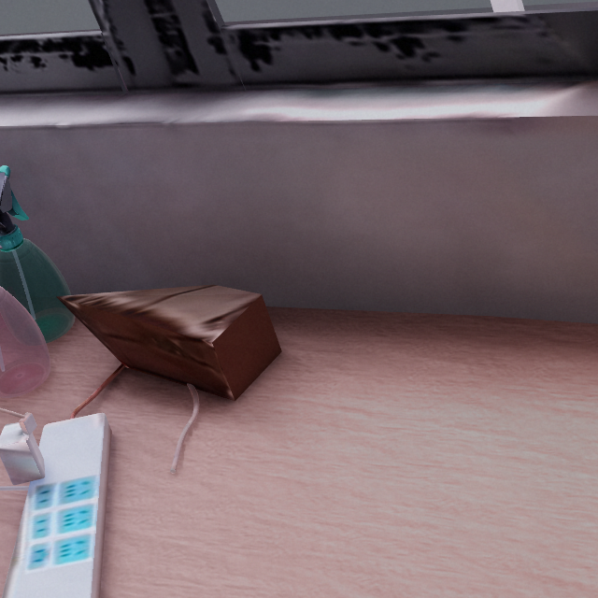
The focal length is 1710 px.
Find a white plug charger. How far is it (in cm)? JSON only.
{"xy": [28, 461], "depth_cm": 170.2}
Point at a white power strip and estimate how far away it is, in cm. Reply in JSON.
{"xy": [50, 566], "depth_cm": 160.1}
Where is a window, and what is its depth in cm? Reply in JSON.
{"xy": [488, 48], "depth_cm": 164.7}
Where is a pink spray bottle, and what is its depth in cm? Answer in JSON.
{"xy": [20, 370], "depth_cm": 186.8}
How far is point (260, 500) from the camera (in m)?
1.637
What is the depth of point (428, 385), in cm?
170.8
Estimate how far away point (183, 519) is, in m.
1.645
